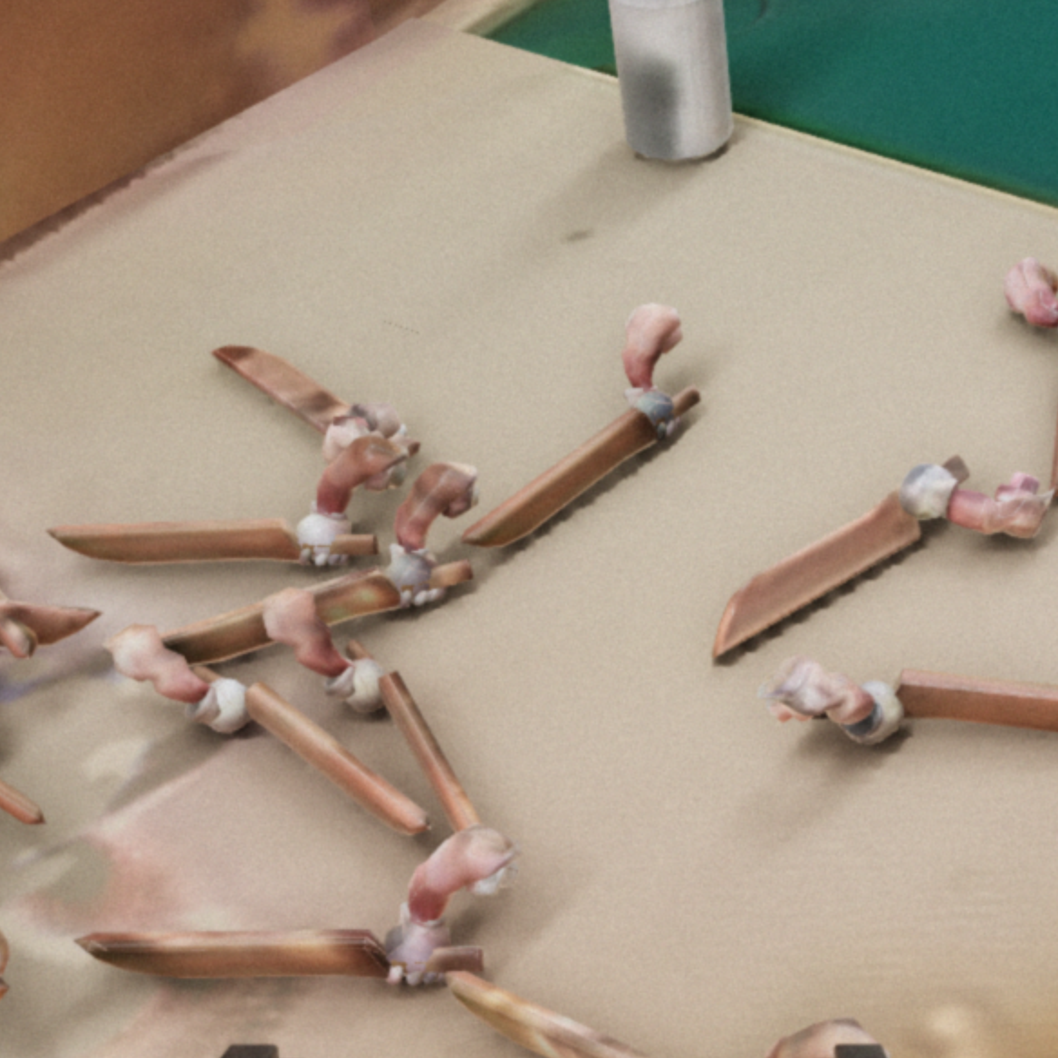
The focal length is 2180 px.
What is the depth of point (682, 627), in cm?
37.0
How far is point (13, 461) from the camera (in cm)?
42.0
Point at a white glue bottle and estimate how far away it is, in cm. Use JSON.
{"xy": [656, 2], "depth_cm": 45.7}
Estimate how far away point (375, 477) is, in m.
0.381
